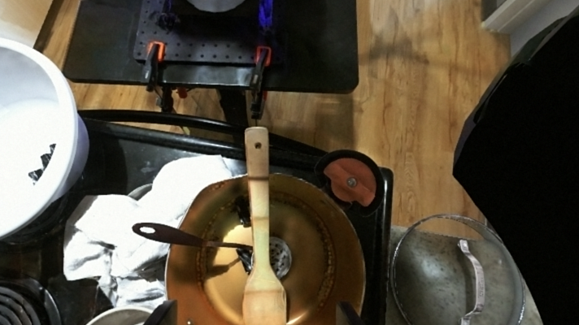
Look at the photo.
> How distant is the slotted spoon located at (171,232) from the gripper fingertips?
17.1 centimetres
> Across and up/down, how far is pixel (185,313) from where the TCP is pointing?
left by 9.3 centimetres; down by 8.1 centimetres
> Find which of the glass pot lid located at (447,252) and the wooden spatula located at (266,288) is closer to the robot's fingertips.
the wooden spatula
> Forward distance along the approach axis, fingertips to pixel (185,313)?
17.3 centimetres
